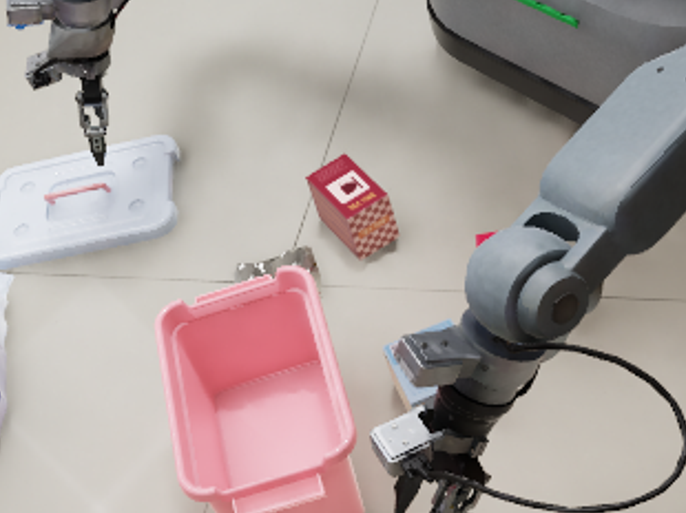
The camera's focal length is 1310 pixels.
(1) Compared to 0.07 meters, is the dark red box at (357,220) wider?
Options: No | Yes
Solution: Yes
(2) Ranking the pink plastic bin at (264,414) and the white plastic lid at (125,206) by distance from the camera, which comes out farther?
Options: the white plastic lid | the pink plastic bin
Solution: the white plastic lid
